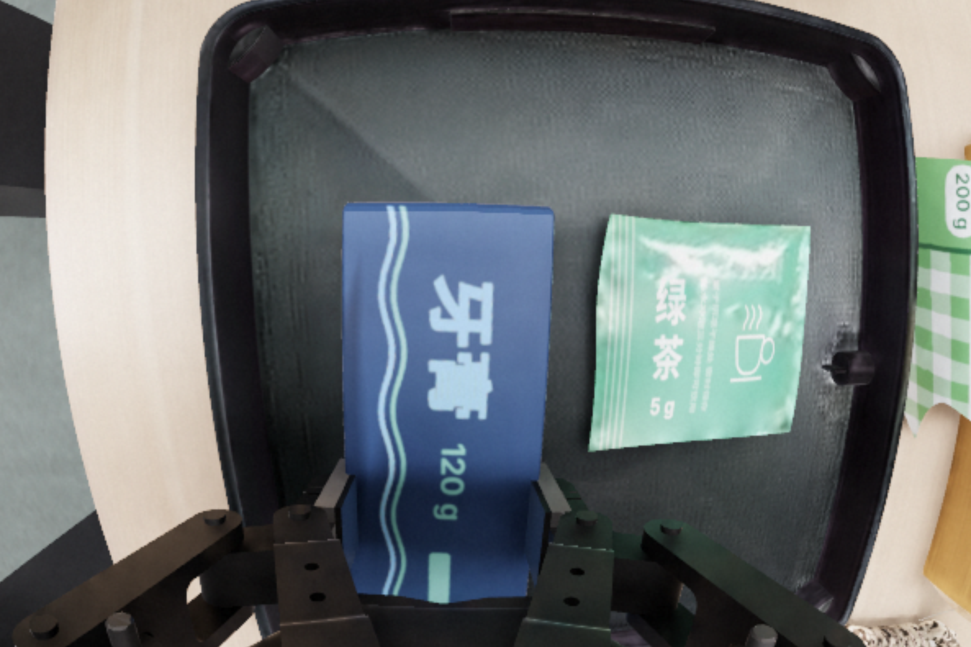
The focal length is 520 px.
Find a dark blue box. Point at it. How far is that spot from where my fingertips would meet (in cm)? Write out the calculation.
Where the fingertips would meet: at (441, 497), depth ≈ 15.0 cm
Dark blue box: at (421, 267), depth ≈ 12.6 cm
Ahead = object depth - fingertip depth = 12.6 - 15.0 = -2.4 cm
Right of the fingertips ≈ -0.5 cm
Down from the fingertips ≈ -6.2 cm
Straight-line distance = sqrt(ahead^2 + right^2 + down^2) = sqrt((-2.4)^2 + (-0.5)^2 + (-6.2)^2) = 6.7 cm
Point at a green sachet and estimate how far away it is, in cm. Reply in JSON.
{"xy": [675, 330], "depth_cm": 18.2}
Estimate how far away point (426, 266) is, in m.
0.126
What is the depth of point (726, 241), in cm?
17.4
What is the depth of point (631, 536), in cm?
11.0
